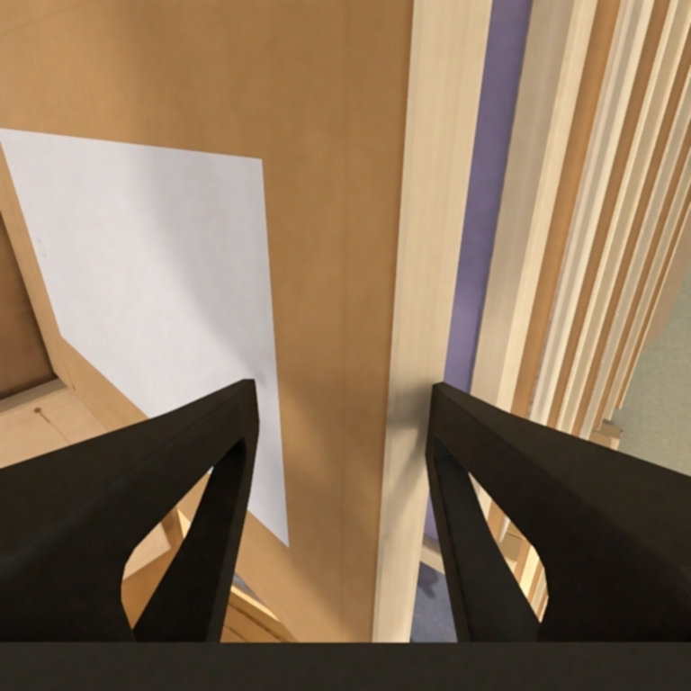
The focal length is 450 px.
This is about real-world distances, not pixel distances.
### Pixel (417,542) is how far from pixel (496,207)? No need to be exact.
4 inches

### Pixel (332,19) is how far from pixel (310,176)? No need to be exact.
1 inch

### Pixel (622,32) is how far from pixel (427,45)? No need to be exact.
4 inches

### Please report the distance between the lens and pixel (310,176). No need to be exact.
3 inches

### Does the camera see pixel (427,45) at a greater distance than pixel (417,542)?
No

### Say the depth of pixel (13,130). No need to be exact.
8 inches

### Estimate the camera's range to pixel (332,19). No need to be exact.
3 inches

